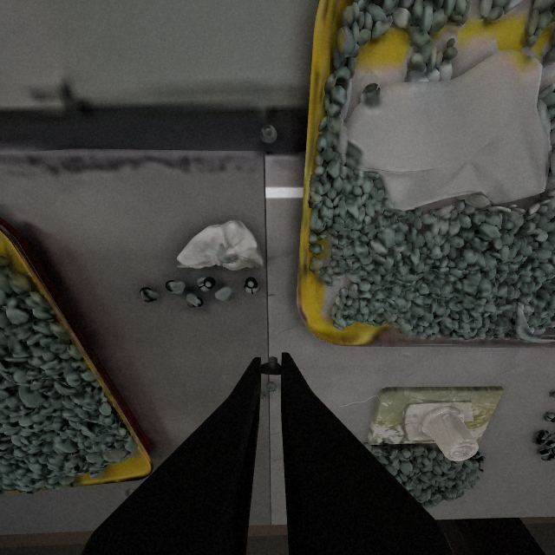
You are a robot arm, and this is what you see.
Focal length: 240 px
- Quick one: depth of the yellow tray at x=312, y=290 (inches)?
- In this image, the depth of the yellow tray at x=312, y=290 is roughly 6.6 inches.
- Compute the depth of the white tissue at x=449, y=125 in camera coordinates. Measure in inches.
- The white tissue at x=449, y=125 has a depth from the camera of 4.7 inches.
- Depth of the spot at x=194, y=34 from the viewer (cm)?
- From the viewpoint of this photo, the spot at x=194, y=34 is 11.7 centimeters away.
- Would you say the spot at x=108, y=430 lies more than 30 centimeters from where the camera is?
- No.
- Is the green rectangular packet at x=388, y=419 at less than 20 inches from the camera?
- Yes.
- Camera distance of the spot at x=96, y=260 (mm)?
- Looking through the camera, the spot at x=96, y=260 is about 158 millimeters away.
